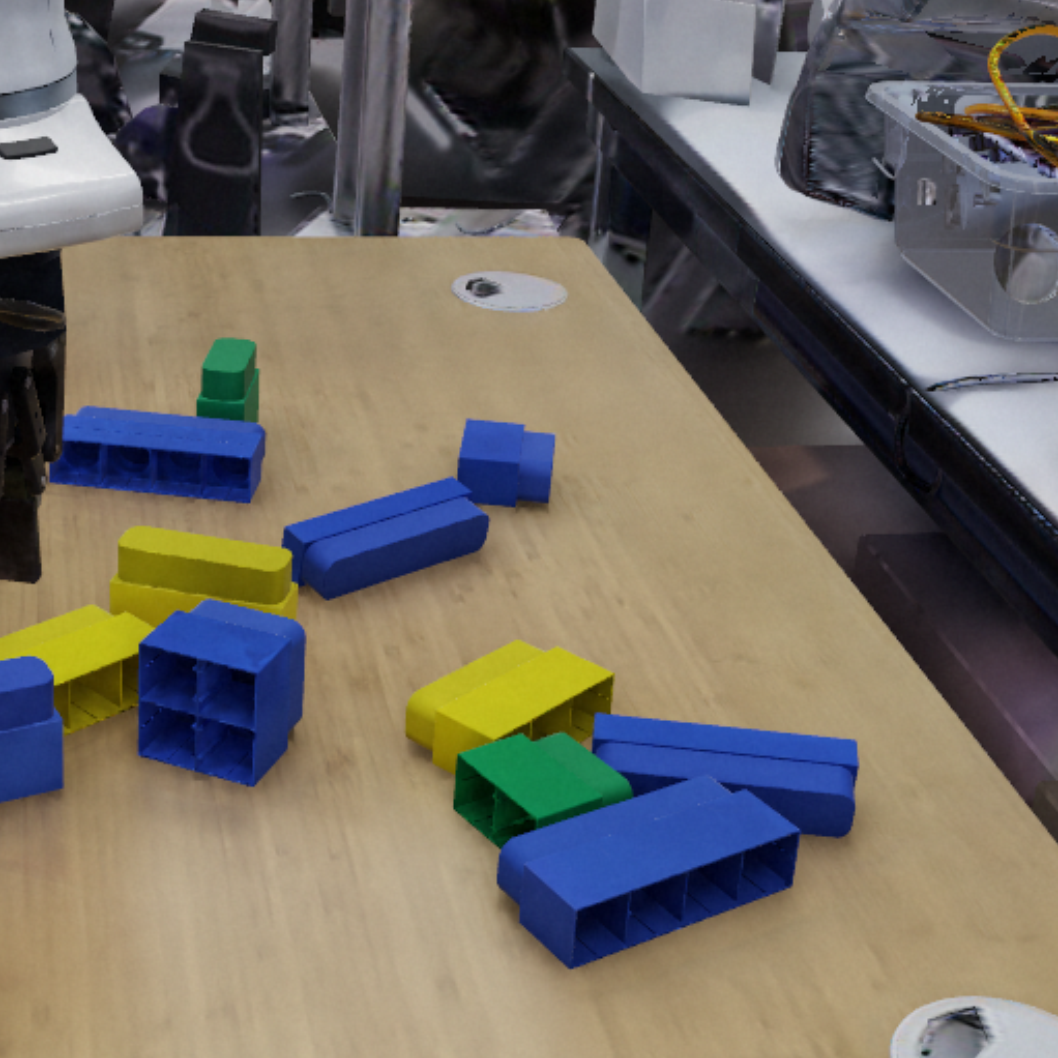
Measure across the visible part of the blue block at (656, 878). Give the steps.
Physical size ~ 6.4 cm
Edges: (627, 799), (675, 929)
Size in the image = sqrt((675 - 627)**2 + (929 - 799)**2) = 139 px
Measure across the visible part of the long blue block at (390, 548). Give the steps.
Physical size ~ 4.8 cm
Edges: (375, 499), (399, 577)
Size in the image = sqrt((399 - 375)**2 + (577 - 499)**2) = 82 px
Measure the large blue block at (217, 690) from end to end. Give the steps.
Physical size ~ 8.3 cm
Edges: (197, 772), (238, 606)
Size in the image = sqrt((238 - 197)**2 + (772 - 606)**2) = 171 px
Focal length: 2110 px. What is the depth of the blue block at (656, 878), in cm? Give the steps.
Depth = focal length * physical size / size in the image = 2110 * 6.4 / 139 = 97.2 cm
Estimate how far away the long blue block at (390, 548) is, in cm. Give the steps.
Depth = focal length * physical size / size in the image = 2110 * 4.8 / 82 = 123.5 cm
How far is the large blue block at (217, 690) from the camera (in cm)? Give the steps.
Depth = focal length * physical size / size in the image = 2110 * 8.3 / 171 = 102.4 cm
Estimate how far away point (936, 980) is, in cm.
90.3
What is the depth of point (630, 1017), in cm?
86.8
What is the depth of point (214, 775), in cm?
101.3
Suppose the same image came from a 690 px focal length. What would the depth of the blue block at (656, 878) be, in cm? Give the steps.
Depth = focal length * physical size / size in the image = 690 * 6.4 / 139 = 31.8 cm
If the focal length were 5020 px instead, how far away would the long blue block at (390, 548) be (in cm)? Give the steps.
Depth = focal length * physical size / size in the image = 5020 * 4.8 / 82 = 293.9 cm
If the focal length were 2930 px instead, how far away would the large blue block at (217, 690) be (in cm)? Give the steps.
Depth = focal length * physical size / size in the image = 2930 * 8.3 / 171 = 142.2 cm
